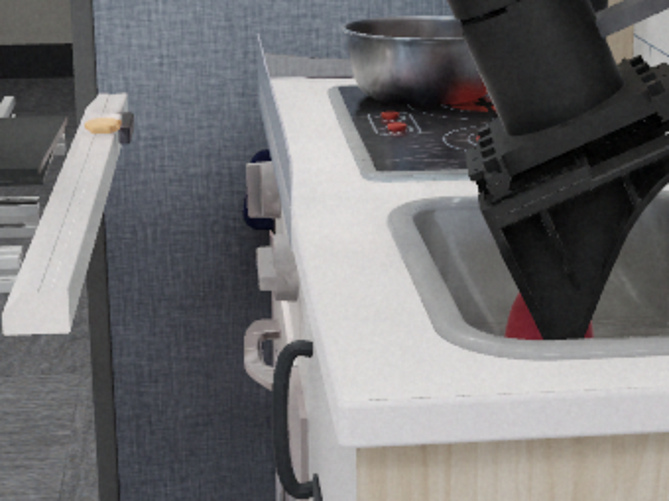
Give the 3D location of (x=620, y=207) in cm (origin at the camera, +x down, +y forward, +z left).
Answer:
(-1.9, 69.5, -12.5)

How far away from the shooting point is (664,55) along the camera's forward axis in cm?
111.6

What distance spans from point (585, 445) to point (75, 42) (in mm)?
767

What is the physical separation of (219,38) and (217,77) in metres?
0.03

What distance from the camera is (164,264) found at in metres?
1.34

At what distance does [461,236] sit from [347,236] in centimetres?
7.8

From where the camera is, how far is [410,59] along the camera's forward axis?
1.08m

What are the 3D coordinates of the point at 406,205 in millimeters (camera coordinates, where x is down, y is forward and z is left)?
(-24, 844, -38)

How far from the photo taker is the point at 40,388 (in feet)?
7.76

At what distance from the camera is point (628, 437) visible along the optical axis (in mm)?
617

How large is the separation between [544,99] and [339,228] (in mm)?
171

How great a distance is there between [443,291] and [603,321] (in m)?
0.19

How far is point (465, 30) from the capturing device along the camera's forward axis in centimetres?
69.4

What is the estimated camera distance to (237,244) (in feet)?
4.40

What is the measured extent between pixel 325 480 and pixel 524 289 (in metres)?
0.16

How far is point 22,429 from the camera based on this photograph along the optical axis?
2.22 meters

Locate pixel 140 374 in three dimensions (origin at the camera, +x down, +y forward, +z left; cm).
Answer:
(10.5, 136.6, 16.4)

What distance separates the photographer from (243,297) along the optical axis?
135.4 cm
